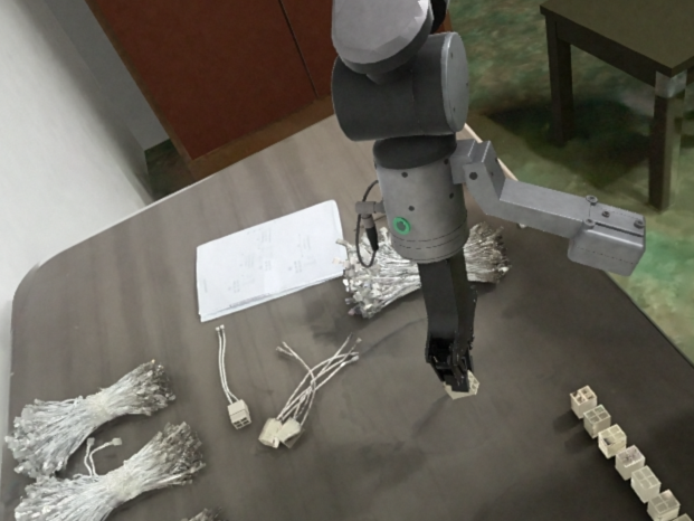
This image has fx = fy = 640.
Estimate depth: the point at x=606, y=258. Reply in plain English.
Roughly 431 mm.

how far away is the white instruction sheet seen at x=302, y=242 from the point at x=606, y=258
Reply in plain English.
Around 491 mm, point to point.

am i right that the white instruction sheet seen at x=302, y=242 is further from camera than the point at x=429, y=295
Yes.

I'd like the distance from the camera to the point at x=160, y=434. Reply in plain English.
Depth: 666 mm.

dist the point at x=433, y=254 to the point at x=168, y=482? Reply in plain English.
Roughly 399 mm.

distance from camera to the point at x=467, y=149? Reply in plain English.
Roughly 437 mm.

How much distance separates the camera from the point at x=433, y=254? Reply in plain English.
Somewhere near 464 mm.

